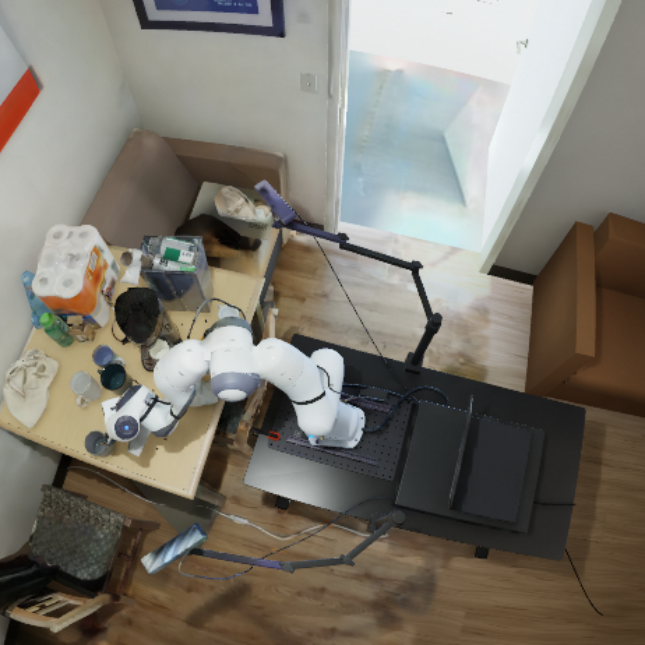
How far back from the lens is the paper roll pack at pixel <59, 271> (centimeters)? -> 176 cm
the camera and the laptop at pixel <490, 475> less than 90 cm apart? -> no
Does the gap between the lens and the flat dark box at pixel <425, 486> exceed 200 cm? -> no
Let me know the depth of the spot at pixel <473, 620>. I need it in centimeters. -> 222 cm
